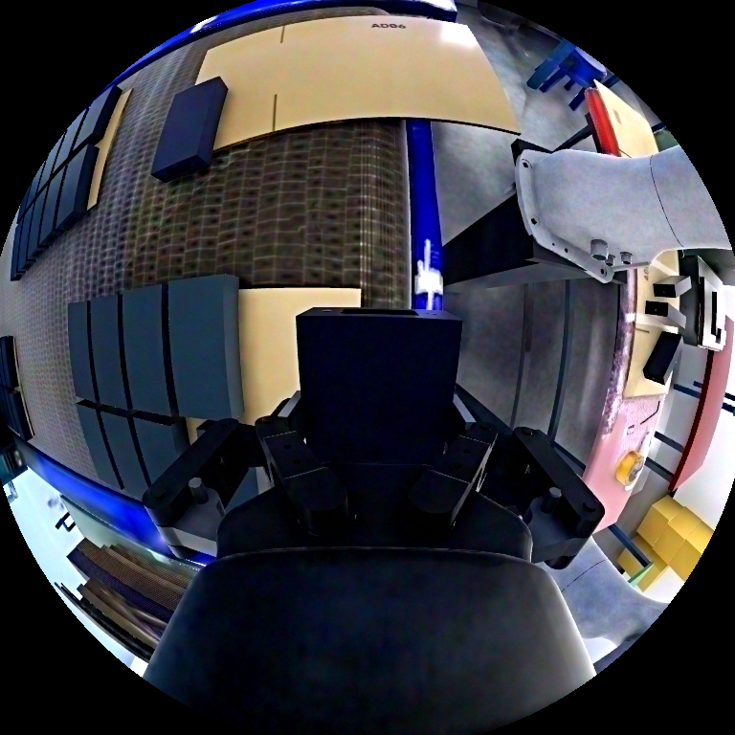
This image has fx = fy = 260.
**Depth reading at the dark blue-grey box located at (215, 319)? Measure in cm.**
~23.0 cm

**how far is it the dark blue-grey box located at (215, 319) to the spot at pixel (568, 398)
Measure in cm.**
~162.4 cm

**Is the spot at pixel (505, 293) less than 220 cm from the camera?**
yes

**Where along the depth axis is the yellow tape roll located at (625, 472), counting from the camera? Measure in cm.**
~47.3 cm

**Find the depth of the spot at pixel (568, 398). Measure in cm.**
~118.9 cm

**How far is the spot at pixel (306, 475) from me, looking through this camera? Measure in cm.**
~6.3 cm

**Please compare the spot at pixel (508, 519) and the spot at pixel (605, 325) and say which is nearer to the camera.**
the spot at pixel (508, 519)

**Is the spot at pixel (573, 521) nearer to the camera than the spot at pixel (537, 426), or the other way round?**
the spot at pixel (573, 521)

